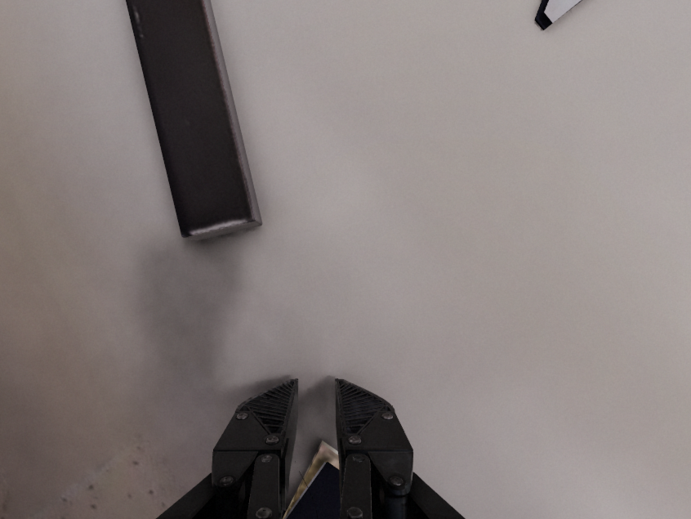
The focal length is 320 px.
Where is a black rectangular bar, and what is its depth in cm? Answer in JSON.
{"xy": [218, 144], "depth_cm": 17.2}
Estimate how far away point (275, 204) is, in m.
0.20
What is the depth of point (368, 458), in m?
0.11
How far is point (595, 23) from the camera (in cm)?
19.3
